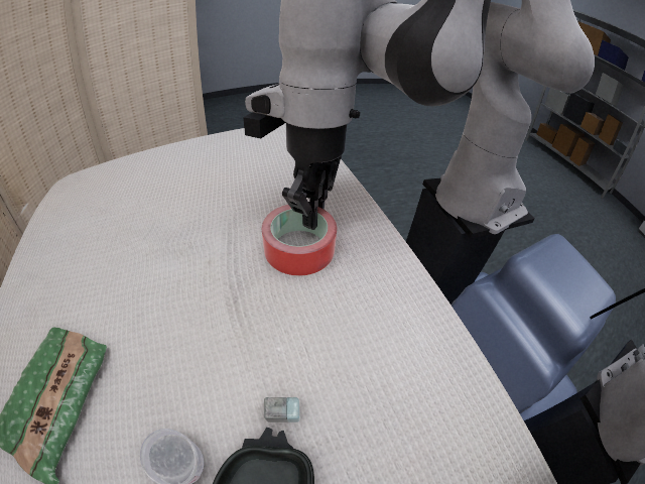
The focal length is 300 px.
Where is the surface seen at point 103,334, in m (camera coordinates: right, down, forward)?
(-0.295, 0.124, 0.312)

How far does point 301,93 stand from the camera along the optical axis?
0.28m

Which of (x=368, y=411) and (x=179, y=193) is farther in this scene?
(x=179, y=193)

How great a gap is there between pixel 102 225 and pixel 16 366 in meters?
0.31

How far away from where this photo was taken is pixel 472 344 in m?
0.34

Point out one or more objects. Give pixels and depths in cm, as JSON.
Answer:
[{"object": "red tape roll", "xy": [282, 225], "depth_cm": 45.1}]

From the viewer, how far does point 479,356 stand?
32.5 cm

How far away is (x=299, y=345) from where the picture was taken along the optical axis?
1.097 ft

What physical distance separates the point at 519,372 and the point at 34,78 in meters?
1.53

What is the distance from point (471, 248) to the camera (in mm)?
542

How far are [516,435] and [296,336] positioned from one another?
0.980 ft

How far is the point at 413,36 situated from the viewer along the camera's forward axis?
0.645 feet

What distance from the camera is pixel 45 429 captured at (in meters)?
0.18

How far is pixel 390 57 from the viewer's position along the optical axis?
0.23 metres

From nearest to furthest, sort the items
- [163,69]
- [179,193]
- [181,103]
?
[179,193] → [163,69] → [181,103]

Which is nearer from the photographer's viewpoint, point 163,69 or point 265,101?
point 265,101

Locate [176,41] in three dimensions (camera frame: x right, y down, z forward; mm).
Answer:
(-594, -817, 923)

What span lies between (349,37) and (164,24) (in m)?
1.11
